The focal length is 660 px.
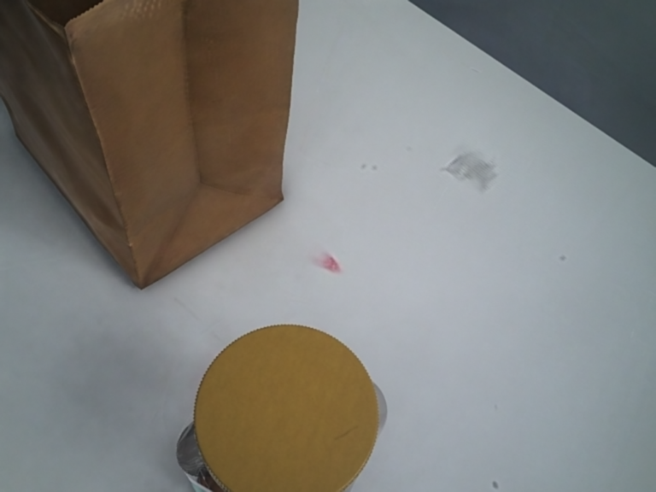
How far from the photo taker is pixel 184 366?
0.492 meters

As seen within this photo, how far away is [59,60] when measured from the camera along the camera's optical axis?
1.035 ft

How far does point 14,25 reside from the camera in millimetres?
359

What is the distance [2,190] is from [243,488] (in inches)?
14.50

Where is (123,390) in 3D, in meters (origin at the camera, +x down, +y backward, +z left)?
(0.105, -0.479, 0.149)

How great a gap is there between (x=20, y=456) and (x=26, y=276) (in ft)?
0.451

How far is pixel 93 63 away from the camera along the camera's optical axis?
0.316m

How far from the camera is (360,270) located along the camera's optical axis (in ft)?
1.779

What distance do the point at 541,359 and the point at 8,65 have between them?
43.5cm

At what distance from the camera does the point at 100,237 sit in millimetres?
510

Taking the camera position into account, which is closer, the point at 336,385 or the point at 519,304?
the point at 336,385

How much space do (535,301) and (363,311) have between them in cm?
14.4

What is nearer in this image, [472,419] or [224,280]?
[472,419]

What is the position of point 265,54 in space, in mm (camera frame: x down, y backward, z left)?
(-115, -397, 38)

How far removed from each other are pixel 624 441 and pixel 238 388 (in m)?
0.323

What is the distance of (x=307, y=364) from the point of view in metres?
0.339

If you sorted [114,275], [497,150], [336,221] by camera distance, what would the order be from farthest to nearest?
1. [497,150]
2. [336,221]
3. [114,275]

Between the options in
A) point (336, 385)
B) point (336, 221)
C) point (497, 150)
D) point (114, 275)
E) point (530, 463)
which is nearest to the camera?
point (336, 385)

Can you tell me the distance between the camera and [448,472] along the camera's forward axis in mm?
473

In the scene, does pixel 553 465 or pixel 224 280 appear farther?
pixel 224 280

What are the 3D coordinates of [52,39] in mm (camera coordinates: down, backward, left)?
(-94, -302, 126)

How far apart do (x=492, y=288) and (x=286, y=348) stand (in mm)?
257

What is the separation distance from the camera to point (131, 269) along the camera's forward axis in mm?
495
